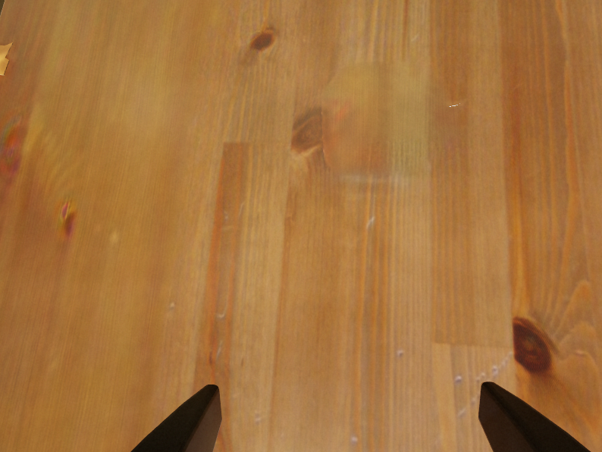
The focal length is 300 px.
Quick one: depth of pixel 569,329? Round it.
I'd estimate 17 centimetres.
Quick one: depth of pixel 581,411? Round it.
I'd estimate 16 centimetres.
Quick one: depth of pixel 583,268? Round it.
I'd estimate 17 centimetres.
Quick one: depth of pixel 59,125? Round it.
I'd estimate 22 centimetres.
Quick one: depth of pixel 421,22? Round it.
I'd estimate 20 centimetres.
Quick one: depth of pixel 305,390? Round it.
I'd estimate 18 centimetres.
